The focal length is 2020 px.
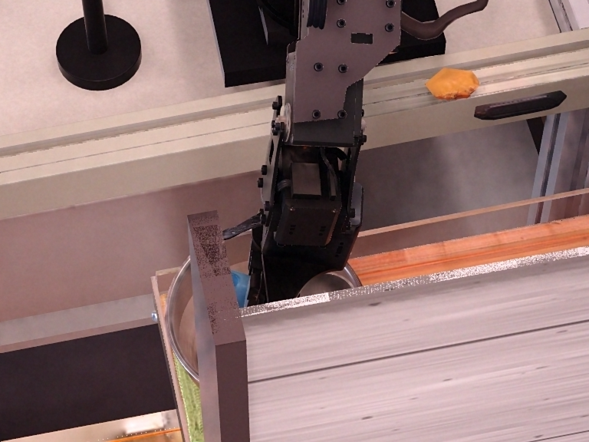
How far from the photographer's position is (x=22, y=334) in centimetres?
161.7

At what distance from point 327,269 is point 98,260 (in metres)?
0.505

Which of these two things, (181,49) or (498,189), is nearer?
(181,49)

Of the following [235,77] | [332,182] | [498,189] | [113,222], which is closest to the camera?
[332,182]

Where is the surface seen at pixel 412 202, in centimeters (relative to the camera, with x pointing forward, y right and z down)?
(168.5, 9.8, -1.5)

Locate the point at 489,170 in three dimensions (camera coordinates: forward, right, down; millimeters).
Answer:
(1702, 164, -42)

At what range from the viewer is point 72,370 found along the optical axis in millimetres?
1814

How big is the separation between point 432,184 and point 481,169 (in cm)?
4.4

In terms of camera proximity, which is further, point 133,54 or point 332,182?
point 133,54

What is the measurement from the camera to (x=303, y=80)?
0.997m

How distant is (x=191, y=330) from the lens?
1219 mm

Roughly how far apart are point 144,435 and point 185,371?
8.9cm

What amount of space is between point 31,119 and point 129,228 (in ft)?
0.625

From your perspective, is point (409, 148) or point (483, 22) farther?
point (409, 148)

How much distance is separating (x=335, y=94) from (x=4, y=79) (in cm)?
45.6

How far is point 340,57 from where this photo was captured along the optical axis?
1.000m

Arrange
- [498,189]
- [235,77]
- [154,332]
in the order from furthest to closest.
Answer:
[154,332] → [498,189] → [235,77]

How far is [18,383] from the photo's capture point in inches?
71.12

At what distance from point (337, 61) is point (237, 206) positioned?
56.1cm

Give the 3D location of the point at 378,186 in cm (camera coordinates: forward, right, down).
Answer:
(169.3, 7.0, -2.9)

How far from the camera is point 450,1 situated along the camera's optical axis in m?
1.435

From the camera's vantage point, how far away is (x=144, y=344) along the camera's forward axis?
5.996 ft

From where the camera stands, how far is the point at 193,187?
1519mm
